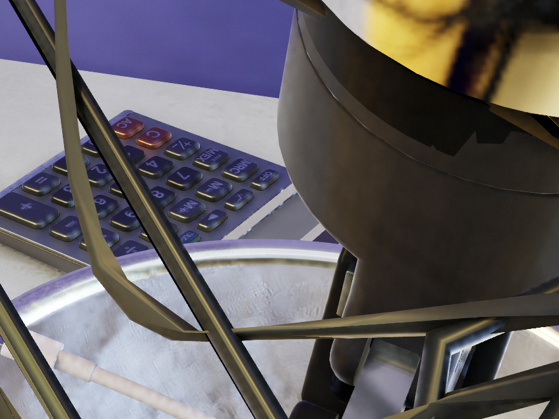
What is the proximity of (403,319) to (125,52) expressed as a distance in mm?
578

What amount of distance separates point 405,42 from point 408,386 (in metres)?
0.082

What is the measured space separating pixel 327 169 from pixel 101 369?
0.463 ft

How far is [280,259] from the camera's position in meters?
0.492

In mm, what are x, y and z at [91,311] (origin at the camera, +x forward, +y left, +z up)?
(478, 50, -27)

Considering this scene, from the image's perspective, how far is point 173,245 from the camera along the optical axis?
0.864 feet

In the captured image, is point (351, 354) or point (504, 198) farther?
point (351, 354)

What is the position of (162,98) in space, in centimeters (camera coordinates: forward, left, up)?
(76.6, 5.0, 4.7)

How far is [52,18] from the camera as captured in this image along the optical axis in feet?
2.643

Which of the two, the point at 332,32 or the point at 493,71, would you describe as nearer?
the point at 493,71

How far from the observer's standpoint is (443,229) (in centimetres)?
28.9

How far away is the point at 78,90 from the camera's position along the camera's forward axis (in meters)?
0.280

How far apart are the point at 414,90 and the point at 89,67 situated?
22.02 inches

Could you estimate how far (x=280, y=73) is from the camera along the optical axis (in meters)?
0.806

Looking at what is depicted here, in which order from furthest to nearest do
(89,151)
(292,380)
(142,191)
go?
(89,151) → (292,380) → (142,191)

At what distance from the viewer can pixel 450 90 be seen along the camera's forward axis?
0.267 m

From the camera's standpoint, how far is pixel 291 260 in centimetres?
49.2

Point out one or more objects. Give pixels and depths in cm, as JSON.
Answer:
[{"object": "white adapter", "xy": [51, 350], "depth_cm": 42.2}]
